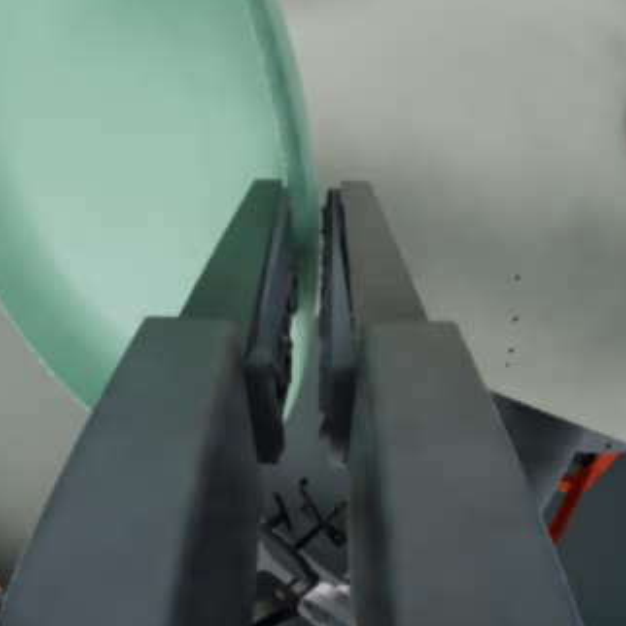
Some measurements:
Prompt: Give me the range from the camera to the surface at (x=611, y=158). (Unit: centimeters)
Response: It's about 20.1 centimeters away.

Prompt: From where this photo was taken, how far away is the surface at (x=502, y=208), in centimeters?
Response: 27.1 centimeters.

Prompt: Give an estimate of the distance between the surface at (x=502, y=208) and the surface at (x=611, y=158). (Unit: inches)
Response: About 3.3 inches.

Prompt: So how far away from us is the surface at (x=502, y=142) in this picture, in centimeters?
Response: Approximately 24.8 centimeters.

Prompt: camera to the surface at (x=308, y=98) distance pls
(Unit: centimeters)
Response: Close to 34.9 centimeters.

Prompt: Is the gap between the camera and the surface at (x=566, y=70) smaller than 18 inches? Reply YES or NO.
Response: YES

